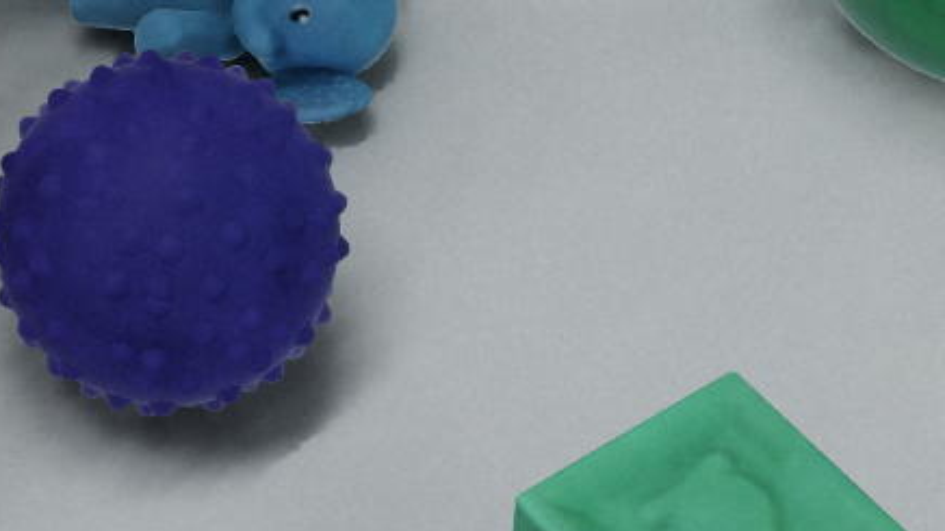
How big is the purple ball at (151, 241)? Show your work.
True size: about 8.2 cm
Edge pixels: (15, 313), (329, 149)
Size in the image = sqrt((329 - 15)^2 + (313 - 149)^2) = 354 px
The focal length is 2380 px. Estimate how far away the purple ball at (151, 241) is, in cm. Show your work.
Depth = focal length * true size / size in the image = 2380 * 8.2 / 354 = 55.1 cm
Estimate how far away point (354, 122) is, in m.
0.651
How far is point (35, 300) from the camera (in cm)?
54.4
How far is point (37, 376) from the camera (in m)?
0.596
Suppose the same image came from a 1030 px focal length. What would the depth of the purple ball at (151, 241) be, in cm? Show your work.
Depth = focal length * true size / size in the image = 1030 * 8.2 / 354 = 23.9 cm
